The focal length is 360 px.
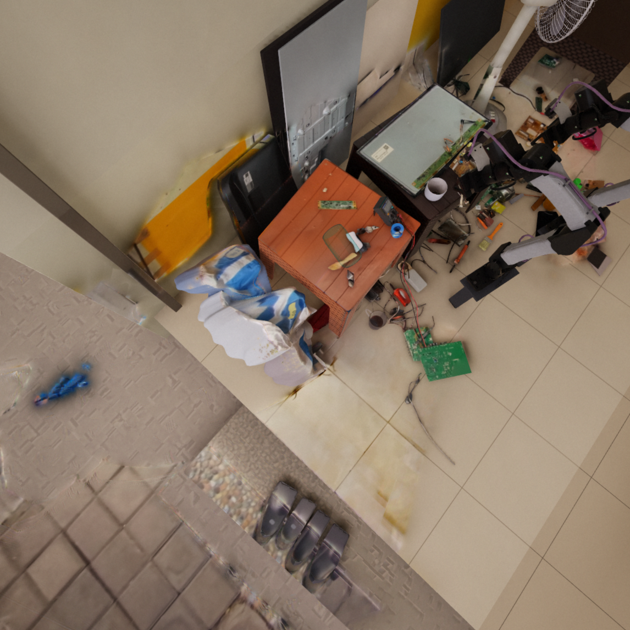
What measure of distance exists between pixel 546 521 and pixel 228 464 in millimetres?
1384

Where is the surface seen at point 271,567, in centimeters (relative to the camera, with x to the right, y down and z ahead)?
(-20.8, 119.0, 167.1)

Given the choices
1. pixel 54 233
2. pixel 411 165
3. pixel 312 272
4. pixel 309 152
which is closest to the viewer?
pixel 54 233

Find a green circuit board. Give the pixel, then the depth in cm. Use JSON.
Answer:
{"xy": [446, 366], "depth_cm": 161.1}

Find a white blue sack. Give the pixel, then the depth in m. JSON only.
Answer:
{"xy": [270, 320], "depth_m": 1.363}

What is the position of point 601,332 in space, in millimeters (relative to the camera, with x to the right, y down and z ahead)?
(1352, 80, 1736)

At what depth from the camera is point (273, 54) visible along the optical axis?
1.072 meters

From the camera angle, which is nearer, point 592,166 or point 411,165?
point 411,165

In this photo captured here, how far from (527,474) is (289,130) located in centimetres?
173.0

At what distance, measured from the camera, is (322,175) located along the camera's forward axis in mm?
1471

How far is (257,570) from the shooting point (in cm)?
166.6

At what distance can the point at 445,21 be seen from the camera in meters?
1.757

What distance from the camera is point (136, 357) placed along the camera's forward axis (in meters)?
1.879

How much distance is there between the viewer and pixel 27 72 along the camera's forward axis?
0.636 m

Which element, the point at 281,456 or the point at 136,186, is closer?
the point at 136,186

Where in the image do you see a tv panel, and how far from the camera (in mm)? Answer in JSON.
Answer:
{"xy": [441, 118], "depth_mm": 1547}

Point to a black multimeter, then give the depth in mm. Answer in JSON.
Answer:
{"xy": [385, 208], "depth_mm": 1346}

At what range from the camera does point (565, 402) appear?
1.642m

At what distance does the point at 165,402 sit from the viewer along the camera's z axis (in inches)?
72.00

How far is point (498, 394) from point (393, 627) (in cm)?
109.5

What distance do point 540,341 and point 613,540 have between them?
0.848 m
